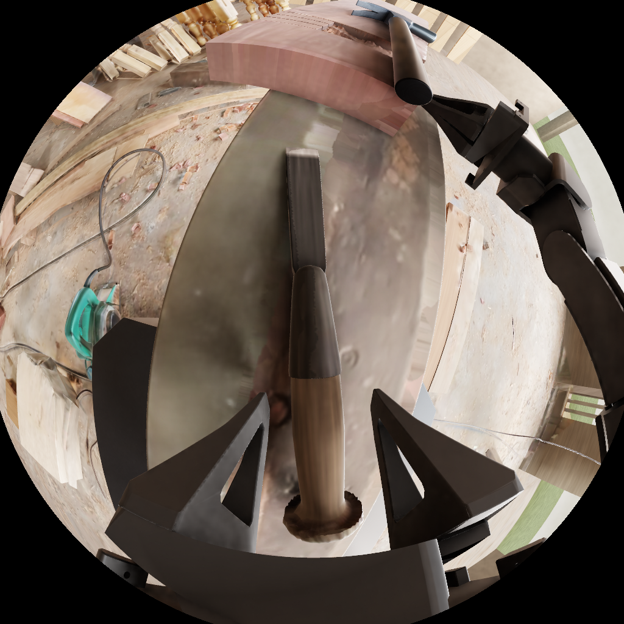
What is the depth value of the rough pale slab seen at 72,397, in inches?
14.4 inches

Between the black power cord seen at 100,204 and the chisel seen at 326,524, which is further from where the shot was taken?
The black power cord

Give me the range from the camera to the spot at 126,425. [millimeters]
241 millimeters

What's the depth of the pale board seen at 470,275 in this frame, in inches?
21.2 inches

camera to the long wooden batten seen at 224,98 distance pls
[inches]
18.6 inches

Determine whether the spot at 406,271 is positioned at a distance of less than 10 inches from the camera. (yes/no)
Yes

